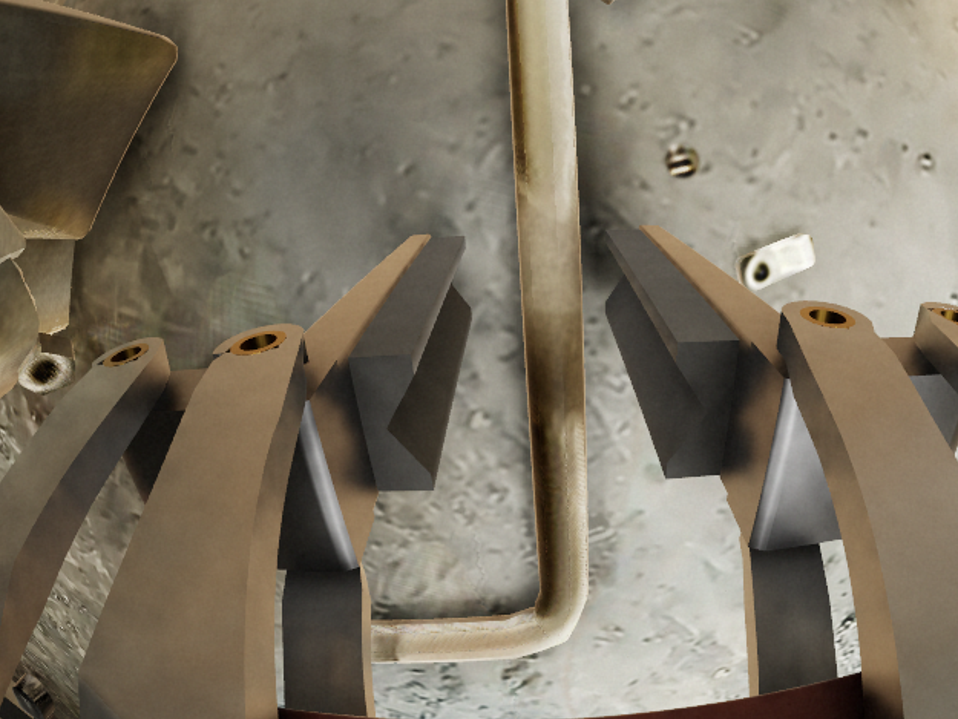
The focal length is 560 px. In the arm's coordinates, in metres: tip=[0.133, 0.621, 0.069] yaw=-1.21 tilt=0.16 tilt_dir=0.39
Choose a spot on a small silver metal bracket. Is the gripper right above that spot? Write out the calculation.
Small silver metal bracket: at (785, 264)
Where the gripper would land: (536, 270)
Error right in the image: about 0.060 m
Error up in the image: about 0.001 m
Image right, in the arm's axes = (cos(yaw), sin(yaw)) = (cos(-1.21), sin(-1.21)) = (0.353, -0.936)
Image up, in the arm's axes = (-sin(yaw), cos(yaw)) = (0.936, 0.353)
Move = error right * image right + error up * image up = 0.060 * (0.353, -0.936) + 0.001 * (0.936, 0.353) = (0.022, -0.056) m
Goal = tip + move = (0.133, 0.621) + (0.022, -0.056) = (0.155, 0.565) m
Distance to move = sqrt(0.022^2 + (-0.056)^2) = 0.060 m
Lined up (within 0.02 m)? 0.060 >= 0.02, so no
